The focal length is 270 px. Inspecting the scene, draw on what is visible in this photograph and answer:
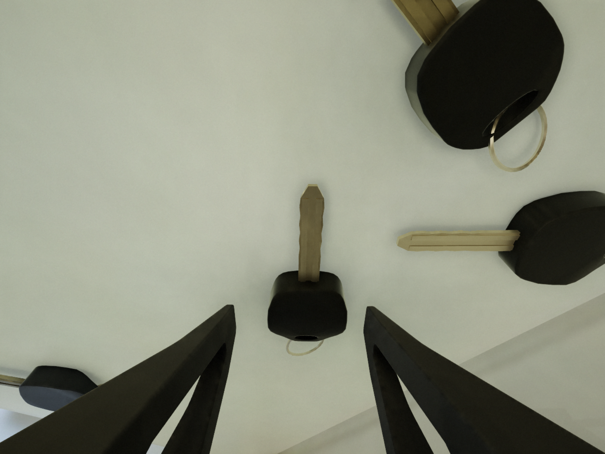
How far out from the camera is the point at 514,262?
0.093 meters

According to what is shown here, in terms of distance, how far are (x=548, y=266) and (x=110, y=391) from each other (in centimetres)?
13.1

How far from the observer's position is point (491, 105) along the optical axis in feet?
0.213

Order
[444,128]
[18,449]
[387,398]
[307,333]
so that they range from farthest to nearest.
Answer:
[307,333]
[387,398]
[444,128]
[18,449]

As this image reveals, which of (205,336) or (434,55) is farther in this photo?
(205,336)

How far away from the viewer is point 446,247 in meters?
0.093

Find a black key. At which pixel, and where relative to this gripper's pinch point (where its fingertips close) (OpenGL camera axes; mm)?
[462,74], offset (37, 73, 51)

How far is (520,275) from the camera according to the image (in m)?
0.094

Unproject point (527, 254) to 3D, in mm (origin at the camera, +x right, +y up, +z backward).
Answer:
(75, -9, -89)

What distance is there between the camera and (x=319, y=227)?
0.089 m

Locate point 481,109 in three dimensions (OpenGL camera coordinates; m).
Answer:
(0.044, 0.029, -0.065)

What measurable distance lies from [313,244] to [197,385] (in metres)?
0.062

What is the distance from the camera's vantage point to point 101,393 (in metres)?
0.053

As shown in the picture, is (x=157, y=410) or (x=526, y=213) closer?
(x=157, y=410)

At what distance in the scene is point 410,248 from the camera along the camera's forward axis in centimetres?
9.3

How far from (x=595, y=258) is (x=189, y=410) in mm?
145

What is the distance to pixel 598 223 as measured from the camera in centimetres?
8.3
